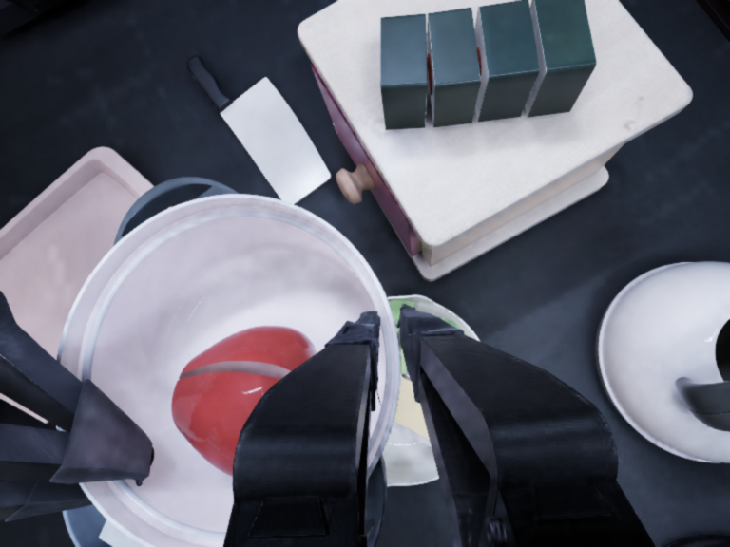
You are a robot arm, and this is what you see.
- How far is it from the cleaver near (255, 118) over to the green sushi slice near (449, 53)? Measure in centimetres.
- Best guess: 20.9 cm.
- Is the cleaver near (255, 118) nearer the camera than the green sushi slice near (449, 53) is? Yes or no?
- No.
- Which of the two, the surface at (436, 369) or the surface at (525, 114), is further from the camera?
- The surface at (525, 114) is further.
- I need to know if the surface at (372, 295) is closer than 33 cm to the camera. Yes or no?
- Yes.
